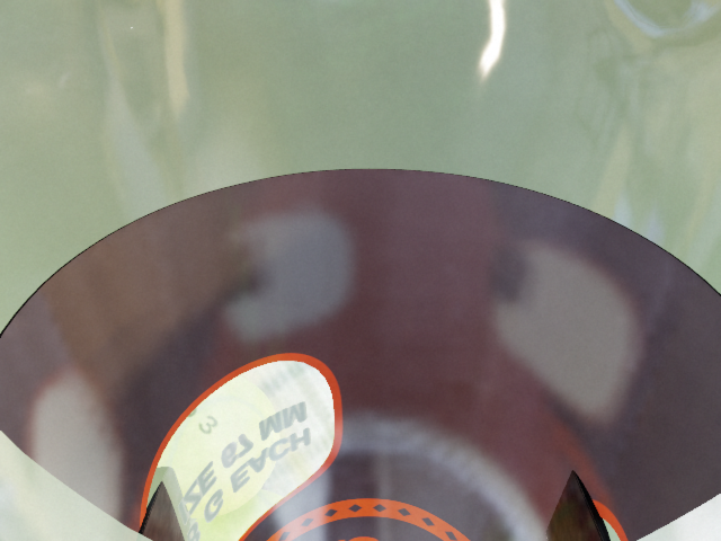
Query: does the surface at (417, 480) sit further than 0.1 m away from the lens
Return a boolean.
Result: true
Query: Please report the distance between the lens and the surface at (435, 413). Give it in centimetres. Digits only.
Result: 11.2
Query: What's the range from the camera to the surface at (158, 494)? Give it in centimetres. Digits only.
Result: 8.1
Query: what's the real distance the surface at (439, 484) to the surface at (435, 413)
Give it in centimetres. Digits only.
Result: 2.6
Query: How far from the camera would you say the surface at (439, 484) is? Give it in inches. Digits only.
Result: 4.9
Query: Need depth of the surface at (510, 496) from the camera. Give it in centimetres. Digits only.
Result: 10.5
